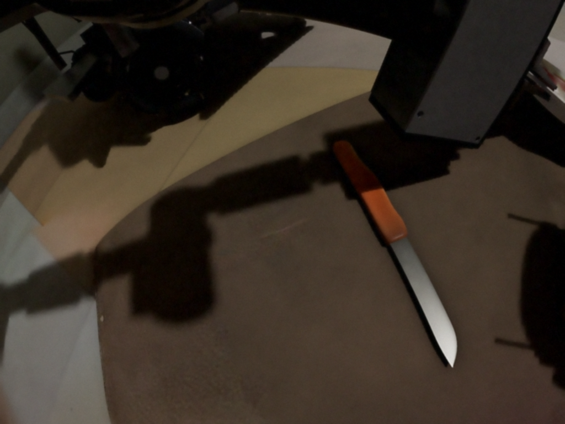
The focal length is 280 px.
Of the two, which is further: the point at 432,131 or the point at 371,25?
the point at 432,131

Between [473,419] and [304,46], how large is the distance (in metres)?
0.484

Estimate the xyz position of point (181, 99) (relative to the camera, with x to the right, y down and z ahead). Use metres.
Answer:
(-0.130, -0.145, 0.320)

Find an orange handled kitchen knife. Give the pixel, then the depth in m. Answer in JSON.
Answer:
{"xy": [390, 224], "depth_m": 0.182}

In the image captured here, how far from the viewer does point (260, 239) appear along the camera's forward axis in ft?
0.697

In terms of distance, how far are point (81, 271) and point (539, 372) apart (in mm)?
429

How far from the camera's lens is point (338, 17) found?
88mm

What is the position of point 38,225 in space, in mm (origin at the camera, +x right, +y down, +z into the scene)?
(-411, 23, 338)

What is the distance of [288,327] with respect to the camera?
17.2 cm

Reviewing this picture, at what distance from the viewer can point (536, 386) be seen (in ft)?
0.326

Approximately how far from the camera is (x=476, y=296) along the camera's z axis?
14.7 centimetres

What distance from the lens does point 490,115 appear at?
13.9cm

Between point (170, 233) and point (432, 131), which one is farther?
point (170, 233)

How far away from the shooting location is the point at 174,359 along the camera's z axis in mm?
176

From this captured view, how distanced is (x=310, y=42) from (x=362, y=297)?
394mm

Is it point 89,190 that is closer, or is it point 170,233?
point 170,233

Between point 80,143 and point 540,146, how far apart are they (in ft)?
2.307

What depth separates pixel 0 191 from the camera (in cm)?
52.2
